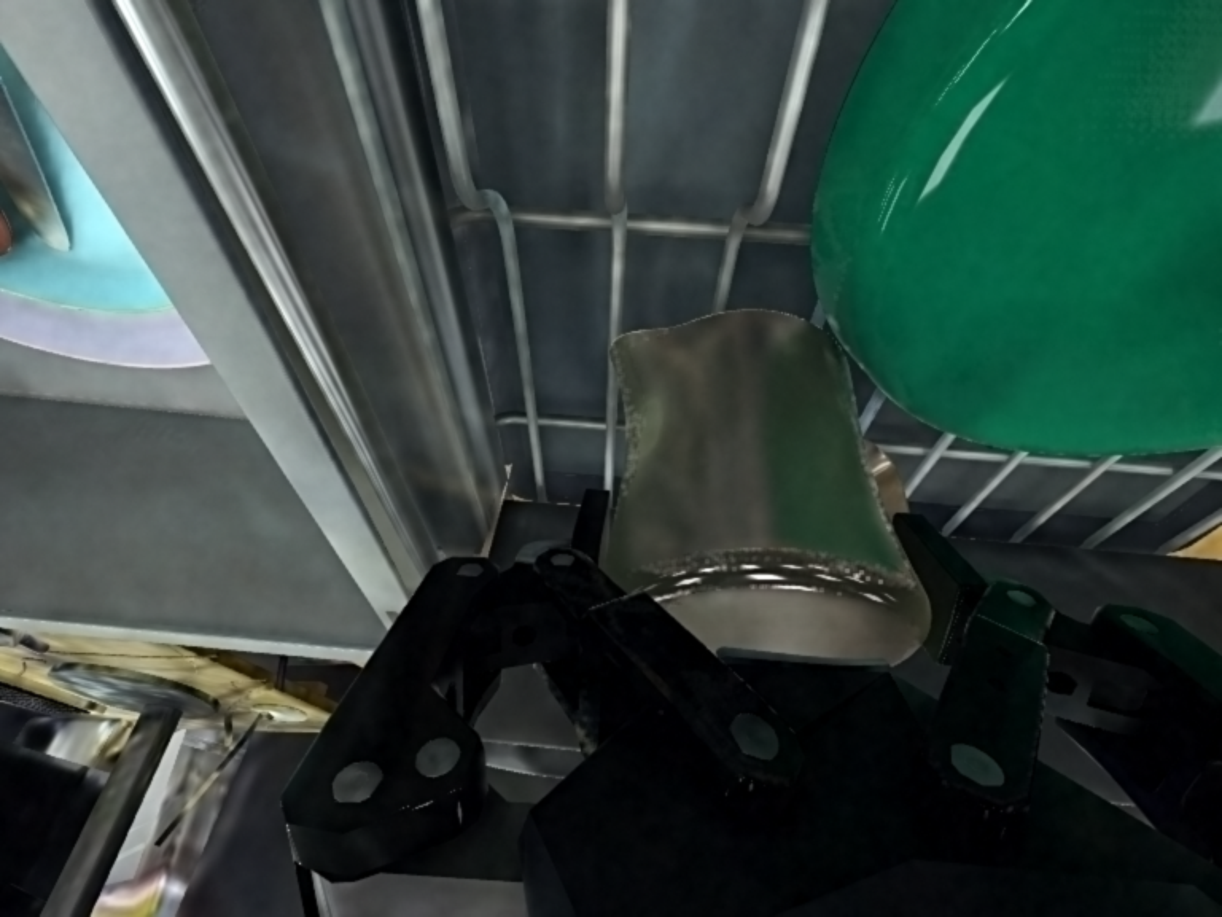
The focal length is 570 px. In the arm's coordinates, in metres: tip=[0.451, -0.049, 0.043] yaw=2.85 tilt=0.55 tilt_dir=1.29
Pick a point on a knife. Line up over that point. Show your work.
Knife: at (34, 188)
Going straight down, the gripper lands at: (729, 365)
Offset right in the picture ≈ -0.246 m
Offset up in the picture ≈ 0.045 m
Picture right, in the arm's axes = (cos(yaw), sin(yaw)) = (cos(2.85), sin(2.85)) = (-0.958, 0.287)
Picture up, in the arm's axes = (-sin(yaw), cos(yaw)) = (-0.287, -0.958)
Move = offset right * picture right + offset up * picture up = -0.246 * (-0.958, 0.287) + 0.045 * (-0.287, -0.958) = (0.223, -0.114) m
Target = tip + move = (0.451, -0.049) + (0.223, -0.114) = (0.674, -0.163) m
Length of the move = sqrt(0.223^2 + (-0.114)^2) = 0.250 m
Lined up before moving (within 0.02 m)? 0.250 >= 0.02, so no
